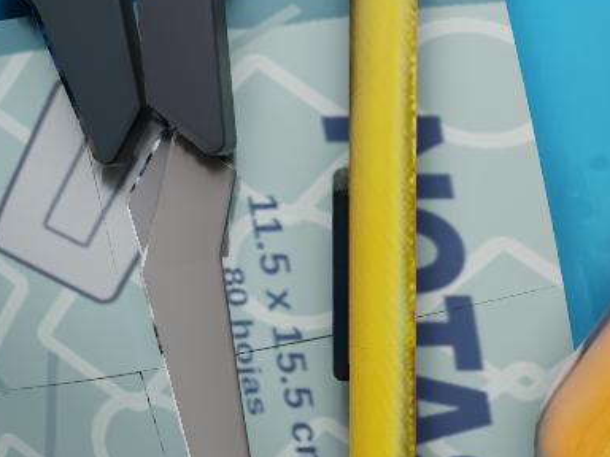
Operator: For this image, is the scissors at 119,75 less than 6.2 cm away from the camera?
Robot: no
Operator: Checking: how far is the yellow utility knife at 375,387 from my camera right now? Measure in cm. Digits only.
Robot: 10.8
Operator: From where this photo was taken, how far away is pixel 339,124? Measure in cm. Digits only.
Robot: 12.9
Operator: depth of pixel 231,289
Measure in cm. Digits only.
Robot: 13.3
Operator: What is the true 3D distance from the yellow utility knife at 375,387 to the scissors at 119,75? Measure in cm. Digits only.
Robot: 5.7
